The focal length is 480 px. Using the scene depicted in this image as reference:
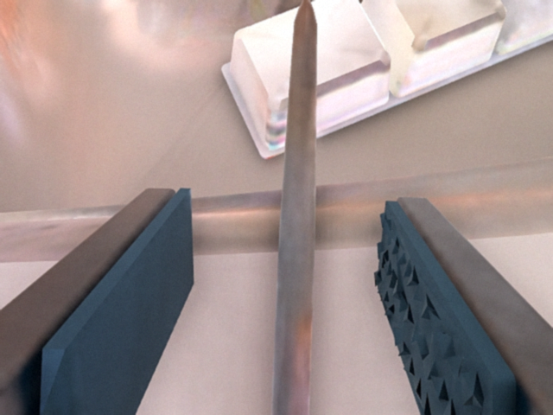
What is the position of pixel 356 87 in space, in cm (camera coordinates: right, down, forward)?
(4.5, -6.7, 26.8)

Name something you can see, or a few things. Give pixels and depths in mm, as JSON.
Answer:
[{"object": "long narrow utensil", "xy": [300, 116], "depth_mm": 102}]

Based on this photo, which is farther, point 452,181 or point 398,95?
point 398,95

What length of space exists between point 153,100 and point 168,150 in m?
0.04

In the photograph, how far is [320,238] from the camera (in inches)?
4.13

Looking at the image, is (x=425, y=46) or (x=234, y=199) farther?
(x=425, y=46)

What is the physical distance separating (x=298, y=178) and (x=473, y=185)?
0.04 metres

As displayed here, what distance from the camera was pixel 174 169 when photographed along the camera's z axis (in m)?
0.29

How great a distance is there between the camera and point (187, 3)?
32.8 centimetres

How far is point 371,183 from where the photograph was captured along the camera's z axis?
113 millimetres

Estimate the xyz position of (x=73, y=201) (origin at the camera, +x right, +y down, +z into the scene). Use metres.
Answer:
(-0.120, -0.003, 0.284)

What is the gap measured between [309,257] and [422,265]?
33 mm

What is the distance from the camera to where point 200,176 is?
293mm

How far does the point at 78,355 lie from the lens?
44 mm

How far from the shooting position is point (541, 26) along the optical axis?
29.5 centimetres

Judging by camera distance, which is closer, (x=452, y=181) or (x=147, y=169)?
(x=452, y=181)

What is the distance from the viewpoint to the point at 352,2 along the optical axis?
0.27 metres

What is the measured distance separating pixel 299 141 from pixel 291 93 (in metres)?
0.01
